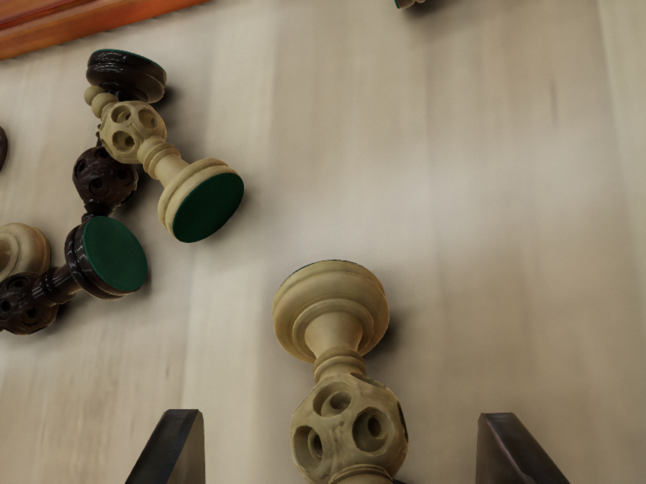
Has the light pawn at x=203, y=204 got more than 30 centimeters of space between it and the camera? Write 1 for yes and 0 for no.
0
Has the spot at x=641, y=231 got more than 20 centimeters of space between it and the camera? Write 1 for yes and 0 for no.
0
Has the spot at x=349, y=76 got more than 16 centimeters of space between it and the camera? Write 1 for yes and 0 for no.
1
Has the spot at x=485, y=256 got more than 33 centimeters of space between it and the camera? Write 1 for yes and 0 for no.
0
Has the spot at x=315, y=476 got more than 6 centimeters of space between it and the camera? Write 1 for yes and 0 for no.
1
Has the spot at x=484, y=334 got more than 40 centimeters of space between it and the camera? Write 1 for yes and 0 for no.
0
